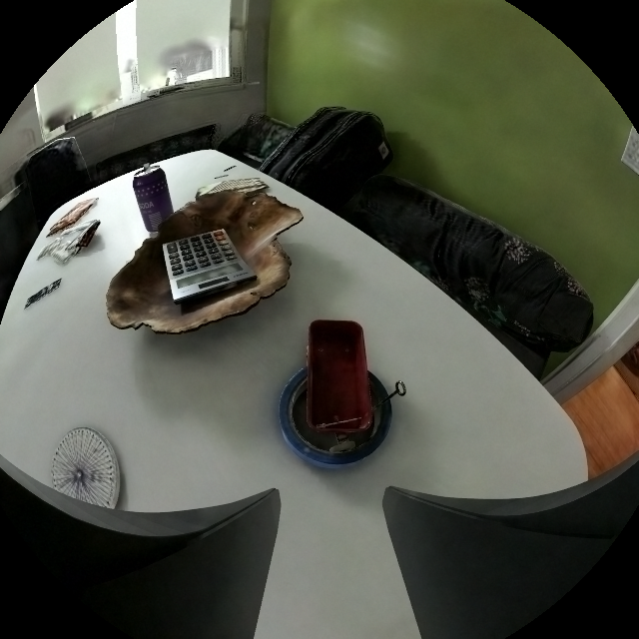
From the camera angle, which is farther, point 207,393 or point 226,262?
point 226,262

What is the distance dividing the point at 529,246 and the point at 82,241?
3.601 feet

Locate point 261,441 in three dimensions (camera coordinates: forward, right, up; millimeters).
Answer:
(199, -50, -106)

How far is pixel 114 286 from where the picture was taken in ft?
0.809

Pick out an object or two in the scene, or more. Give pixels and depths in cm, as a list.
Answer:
- grey calculator (203, 272): 28.3 cm
- dark floral cushion (557, 308): 43.3 cm
- red wagon (349, 379): 21.6 cm
- purple soda can (152, 205): 35.3 cm

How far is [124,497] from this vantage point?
5.52 inches

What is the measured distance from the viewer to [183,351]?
0.815ft

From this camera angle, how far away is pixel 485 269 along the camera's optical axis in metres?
0.599

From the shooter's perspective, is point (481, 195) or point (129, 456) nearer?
point (129, 456)

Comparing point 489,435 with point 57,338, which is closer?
point 489,435

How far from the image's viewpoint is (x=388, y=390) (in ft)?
0.785

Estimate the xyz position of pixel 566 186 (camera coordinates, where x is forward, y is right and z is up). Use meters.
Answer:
(0.402, 0.701, 0.378)

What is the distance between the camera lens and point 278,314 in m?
0.293

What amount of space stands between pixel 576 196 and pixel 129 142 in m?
2.202

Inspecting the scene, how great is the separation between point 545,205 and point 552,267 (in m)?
0.216

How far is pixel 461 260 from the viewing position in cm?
64.8

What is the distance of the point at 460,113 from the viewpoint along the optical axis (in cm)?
55.7

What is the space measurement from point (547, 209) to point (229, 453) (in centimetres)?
92.6
